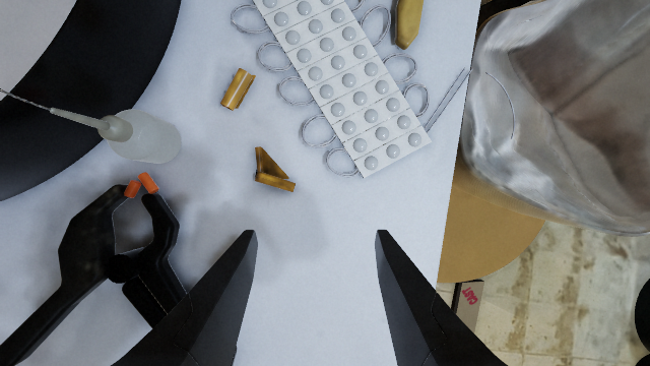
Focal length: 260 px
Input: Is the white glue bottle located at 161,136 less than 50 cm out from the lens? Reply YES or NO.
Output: YES
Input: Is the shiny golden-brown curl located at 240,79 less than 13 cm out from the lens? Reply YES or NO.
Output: NO
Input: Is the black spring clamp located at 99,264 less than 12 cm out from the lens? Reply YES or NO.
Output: NO
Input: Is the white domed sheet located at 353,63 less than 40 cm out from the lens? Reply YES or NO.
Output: YES
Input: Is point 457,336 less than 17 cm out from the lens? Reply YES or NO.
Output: YES
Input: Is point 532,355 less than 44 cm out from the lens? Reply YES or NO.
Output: NO
